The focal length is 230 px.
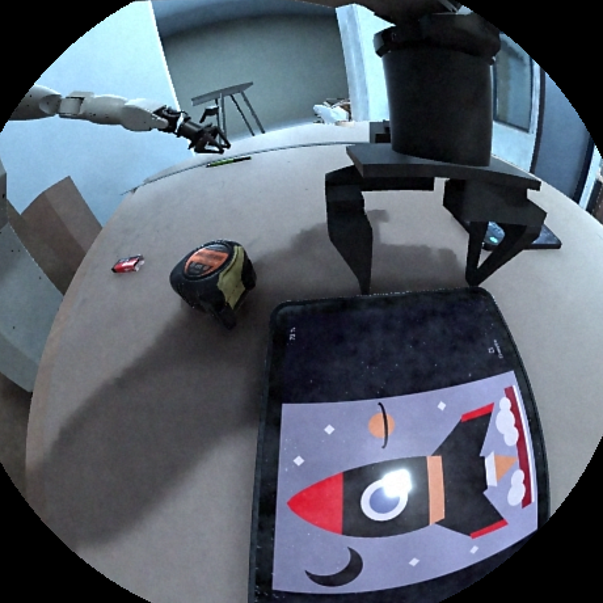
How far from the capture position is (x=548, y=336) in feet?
0.369

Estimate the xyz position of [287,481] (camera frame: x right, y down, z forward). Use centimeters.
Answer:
(-0.6, 8.5, 8.7)

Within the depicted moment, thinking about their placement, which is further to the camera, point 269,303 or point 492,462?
point 269,303

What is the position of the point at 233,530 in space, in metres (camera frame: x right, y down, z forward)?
(-0.035, 0.123, 0.078)

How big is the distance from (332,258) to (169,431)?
18.7 centimetres

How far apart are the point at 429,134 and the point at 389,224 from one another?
160mm

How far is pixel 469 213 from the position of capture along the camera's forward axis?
85mm

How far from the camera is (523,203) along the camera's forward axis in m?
0.076

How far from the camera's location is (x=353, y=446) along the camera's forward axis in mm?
95

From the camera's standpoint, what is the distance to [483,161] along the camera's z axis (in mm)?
71

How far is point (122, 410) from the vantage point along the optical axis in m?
0.128

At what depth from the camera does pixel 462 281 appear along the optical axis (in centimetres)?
16.4

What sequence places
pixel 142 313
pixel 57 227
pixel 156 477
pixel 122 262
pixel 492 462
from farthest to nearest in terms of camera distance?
pixel 57 227
pixel 122 262
pixel 142 313
pixel 156 477
pixel 492 462

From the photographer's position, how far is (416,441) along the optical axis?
9.0 centimetres

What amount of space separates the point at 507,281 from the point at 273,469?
236 mm

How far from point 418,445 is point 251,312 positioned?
0.469 feet

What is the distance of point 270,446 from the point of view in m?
0.099

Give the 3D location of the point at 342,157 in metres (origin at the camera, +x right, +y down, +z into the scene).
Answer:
(0.086, -0.290, 0.404)

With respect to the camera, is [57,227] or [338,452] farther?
[57,227]

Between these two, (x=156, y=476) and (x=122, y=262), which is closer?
(x=156, y=476)

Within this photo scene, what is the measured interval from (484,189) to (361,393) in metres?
0.119

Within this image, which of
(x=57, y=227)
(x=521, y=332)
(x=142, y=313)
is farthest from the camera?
(x=57, y=227)

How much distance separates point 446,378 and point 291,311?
0.344ft
